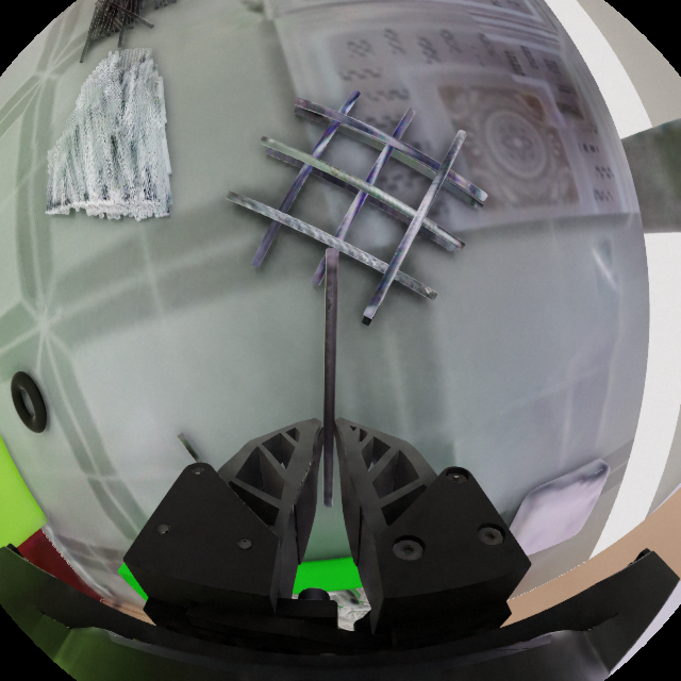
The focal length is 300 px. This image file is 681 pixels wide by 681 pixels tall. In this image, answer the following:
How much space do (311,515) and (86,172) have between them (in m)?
0.231

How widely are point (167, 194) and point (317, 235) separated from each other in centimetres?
9.6

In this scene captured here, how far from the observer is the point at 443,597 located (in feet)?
0.100

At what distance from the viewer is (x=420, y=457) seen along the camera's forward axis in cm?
7.8

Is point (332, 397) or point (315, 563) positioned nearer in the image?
point (332, 397)

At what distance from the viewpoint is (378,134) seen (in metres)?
0.123

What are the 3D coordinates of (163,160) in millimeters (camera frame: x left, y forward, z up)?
(104, 130, 106)

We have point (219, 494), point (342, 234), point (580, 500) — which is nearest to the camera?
point (219, 494)

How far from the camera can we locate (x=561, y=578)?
0.226 meters

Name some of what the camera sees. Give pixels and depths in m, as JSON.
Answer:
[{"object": "pale purple block", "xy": [545, 524], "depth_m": 0.176}, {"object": "rod", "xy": [329, 346], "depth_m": 0.111}, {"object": "small black ring", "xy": [25, 378], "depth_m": 0.148}]

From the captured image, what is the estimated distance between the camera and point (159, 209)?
0.444 ft

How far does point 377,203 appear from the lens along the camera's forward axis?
139 mm

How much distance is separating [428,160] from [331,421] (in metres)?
0.133

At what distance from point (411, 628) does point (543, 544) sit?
273 millimetres

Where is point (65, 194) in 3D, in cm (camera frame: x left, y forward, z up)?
(18.9, 12.3, 10.1)

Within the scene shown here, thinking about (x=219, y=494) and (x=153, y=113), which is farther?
(x=153, y=113)

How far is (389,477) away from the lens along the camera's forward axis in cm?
8.0

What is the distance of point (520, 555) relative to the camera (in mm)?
33
